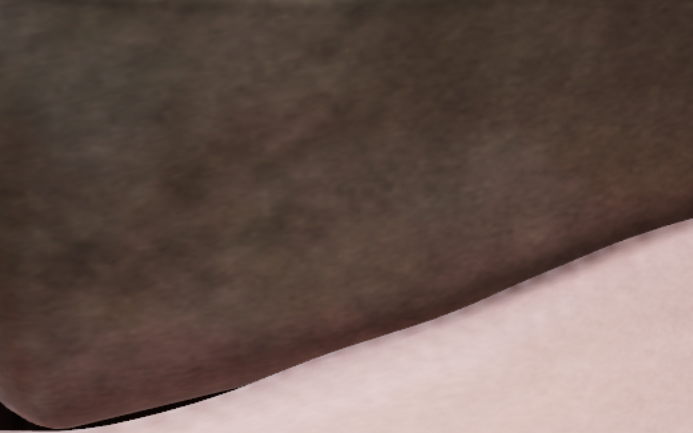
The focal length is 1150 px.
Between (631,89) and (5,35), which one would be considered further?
(631,89)

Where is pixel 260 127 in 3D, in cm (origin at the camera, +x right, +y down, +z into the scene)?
(-2.0, -2.1, 27.3)

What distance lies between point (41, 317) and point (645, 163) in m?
0.170

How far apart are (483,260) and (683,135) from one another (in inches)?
2.57

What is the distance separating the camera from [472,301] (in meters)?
0.342

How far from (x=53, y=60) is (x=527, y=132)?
125 millimetres

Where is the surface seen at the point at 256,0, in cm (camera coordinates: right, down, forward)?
(-2.0, -4.8, 25.6)

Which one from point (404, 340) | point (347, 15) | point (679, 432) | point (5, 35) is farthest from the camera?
point (404, 340)

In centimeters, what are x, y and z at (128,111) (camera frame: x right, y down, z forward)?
(-4.9, -2.4, 25.8)

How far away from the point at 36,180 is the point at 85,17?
0.041 meters

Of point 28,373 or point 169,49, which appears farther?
point 28,373

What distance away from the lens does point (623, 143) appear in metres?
0.318

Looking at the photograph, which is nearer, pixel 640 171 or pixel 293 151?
pixel 293 151

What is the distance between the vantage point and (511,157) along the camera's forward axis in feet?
1.009

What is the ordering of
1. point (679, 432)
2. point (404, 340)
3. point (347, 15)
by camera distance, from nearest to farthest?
point (347, 15) < point (679, 432) < point (404, 340)

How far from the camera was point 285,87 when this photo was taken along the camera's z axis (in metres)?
0.269

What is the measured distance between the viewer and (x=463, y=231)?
1.043 feet

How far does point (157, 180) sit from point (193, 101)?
22 mm

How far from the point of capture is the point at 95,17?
24.6cm

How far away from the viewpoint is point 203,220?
0.927 ft

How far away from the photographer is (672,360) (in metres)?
0.304

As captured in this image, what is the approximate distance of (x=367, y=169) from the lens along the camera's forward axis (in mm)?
292
